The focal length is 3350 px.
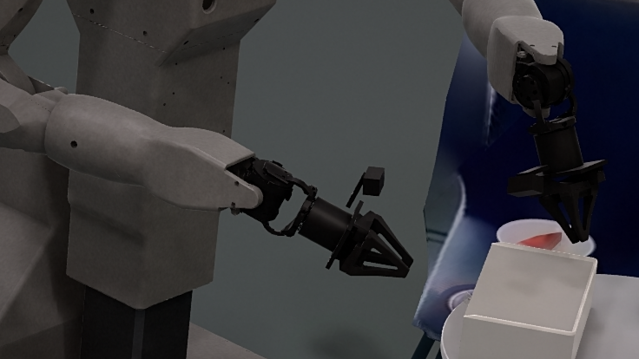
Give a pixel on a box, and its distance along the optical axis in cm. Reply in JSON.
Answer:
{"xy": [503, 330], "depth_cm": 435.5}

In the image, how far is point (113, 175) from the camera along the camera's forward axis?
454.8 centimetres

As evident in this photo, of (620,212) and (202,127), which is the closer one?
(202,127)

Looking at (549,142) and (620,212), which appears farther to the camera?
(620,212)

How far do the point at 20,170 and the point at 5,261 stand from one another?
5.55 inches

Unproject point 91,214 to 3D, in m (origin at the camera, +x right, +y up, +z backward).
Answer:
(-0.333, -0.051, -4.908)

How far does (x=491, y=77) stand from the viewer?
4.60m

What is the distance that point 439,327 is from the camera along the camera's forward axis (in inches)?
199.13

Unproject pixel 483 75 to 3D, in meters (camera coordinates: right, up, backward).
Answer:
(0.261, 0.165, -5.345)

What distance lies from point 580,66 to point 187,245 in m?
0.78

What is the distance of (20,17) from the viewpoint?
4.63 meters

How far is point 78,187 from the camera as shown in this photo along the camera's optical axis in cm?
490.4

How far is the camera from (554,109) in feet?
17.54

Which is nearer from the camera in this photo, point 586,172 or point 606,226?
point 586,172

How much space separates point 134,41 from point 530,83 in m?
0.62

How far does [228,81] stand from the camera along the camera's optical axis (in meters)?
4.88

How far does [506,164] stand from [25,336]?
869 mm

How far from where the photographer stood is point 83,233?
493.6 centimetres
